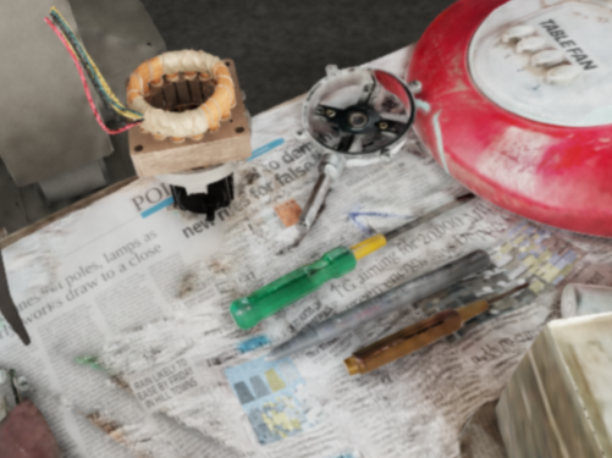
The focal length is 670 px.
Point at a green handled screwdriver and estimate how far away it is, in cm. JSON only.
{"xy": [240, 313], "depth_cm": 40.8}
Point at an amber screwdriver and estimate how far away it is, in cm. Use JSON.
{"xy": [409, 337], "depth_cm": 38.5}
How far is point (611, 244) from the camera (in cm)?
42.4
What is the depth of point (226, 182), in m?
0.462
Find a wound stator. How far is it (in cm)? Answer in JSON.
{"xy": [213, 133], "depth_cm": 41.4}
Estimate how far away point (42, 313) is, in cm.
44.7
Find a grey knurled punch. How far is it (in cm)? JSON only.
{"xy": [479, 257], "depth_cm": 41.6}
